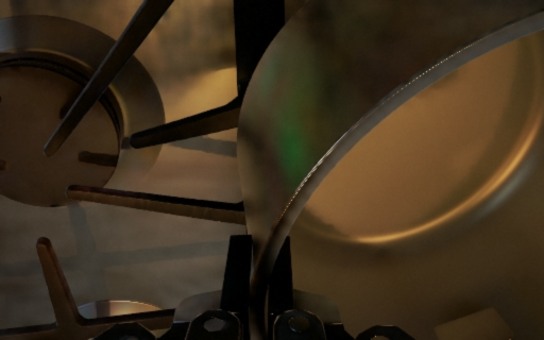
Looking through the camera, the surface at column 143, row 91 is about 30.7 cm away.
From the lens, the surface at column 137, row 179 is about 34.3 cm away.
In camera coordinates, the surface at column 296, row 268 has a depth of 22.7 cm.
The Euclidean distance from the surface at column 143, row 91 to the surface at column 378, row 310 measures 19.2 cm.
The z-distance from the camera to the surface at column 406, row 31 is 12.1 cm.
From the camera's viewpoint, the farther of the surface at column 465, row 82 and the surface at column 199, row 217 is the surface at column 199, row 217.
The distance separating the surface at column 137, row 179 and the surface at column 465, row 82 is roughly 22.5 cm.
